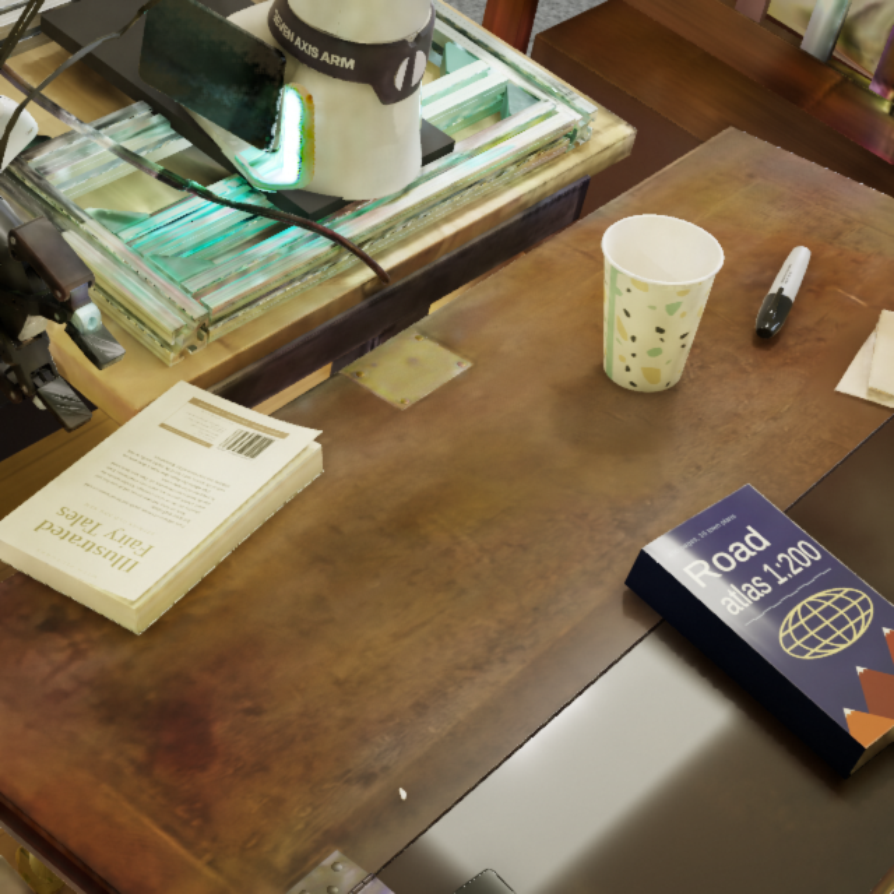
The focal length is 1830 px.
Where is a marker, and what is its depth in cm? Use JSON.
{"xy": [801, 254], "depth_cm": 150.8}
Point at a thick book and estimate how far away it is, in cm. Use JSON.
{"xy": [830, 686], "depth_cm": 113.2}
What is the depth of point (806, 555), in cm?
120.8
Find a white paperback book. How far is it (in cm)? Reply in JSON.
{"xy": [243, 467], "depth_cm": 123.7}
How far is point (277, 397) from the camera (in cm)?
246.2
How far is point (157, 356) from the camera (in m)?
1.38
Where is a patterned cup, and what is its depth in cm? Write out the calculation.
Position in the image: (640, 309)
Endpoints: (662, 215), (662, 389)
Size in the image = 389 − 215 = 174 px
True size ≈ 13.0 cm
Depth = focal length × true size ÷ size in the image = 1830 × 13.0 ÷ 174 = 136.7 cm
